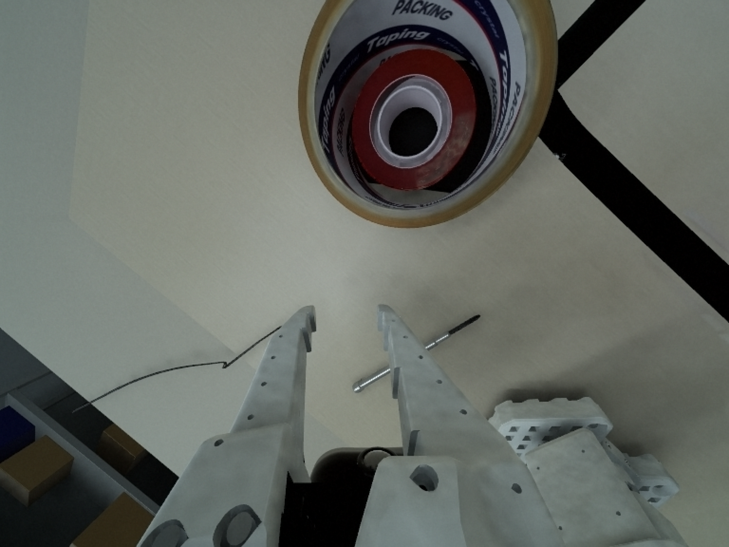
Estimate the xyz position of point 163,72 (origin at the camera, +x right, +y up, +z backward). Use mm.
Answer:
(-139, 139, -165)

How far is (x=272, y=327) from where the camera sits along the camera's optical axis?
0.707 ft

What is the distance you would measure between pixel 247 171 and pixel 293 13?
94 mm

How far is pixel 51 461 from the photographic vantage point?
3.380ft

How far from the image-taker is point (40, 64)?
0.662 feet

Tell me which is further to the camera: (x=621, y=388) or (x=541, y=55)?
(x=621, y=388)

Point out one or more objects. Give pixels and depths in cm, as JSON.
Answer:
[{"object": "small red tape roll", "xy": [434, 80], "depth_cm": 10.0}]

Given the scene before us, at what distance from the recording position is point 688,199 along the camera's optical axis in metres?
0.118

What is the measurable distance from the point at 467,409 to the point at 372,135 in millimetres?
116

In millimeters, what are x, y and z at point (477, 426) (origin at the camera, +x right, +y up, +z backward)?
(27, -36, -56)

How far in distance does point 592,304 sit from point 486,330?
61mm

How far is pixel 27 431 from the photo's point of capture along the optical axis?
104.6 centimetres

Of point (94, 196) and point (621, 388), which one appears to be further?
point (94, 196)

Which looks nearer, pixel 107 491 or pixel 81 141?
pixel 81 141

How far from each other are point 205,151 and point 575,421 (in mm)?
304

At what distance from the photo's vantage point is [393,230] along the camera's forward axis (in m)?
0.160

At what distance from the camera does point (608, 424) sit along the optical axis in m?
0.138

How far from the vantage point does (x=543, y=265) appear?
14.4 cm
